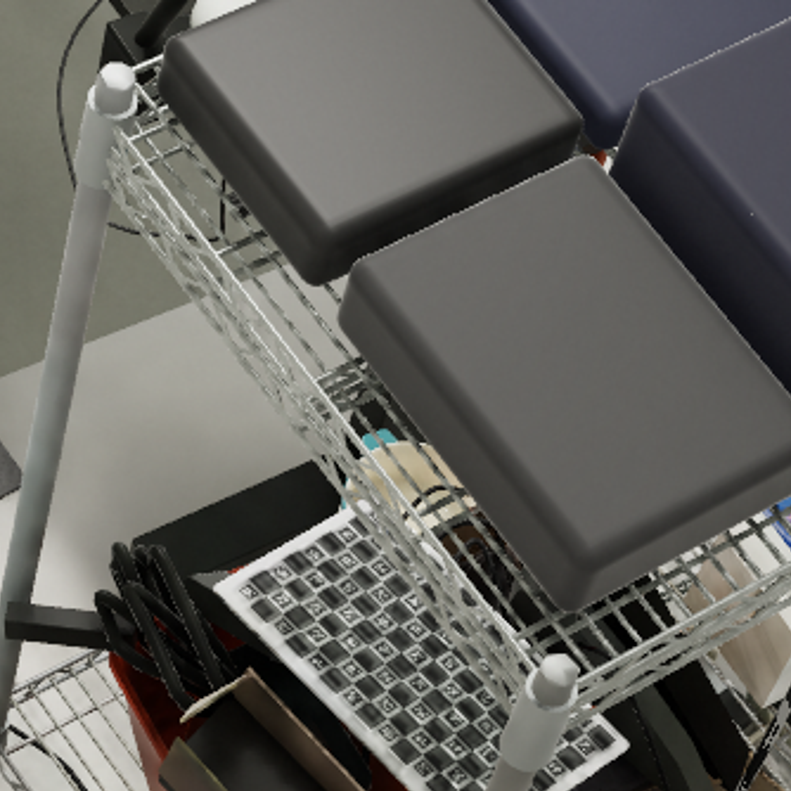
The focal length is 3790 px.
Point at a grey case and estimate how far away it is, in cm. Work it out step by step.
Pixel: (555, 351)
Opposite edges: (451, 215), (705, 542)
Span in pixels = √((705 - 451)² + (542 - 215)²) = 414 px
Real span ≈ 26.6 cm
Depth = focal length · real span / span in pixels = 3790 · 26.6 / 414 = 243.5 cm
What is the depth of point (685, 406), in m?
2.381
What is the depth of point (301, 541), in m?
3.000
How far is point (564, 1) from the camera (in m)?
2.574
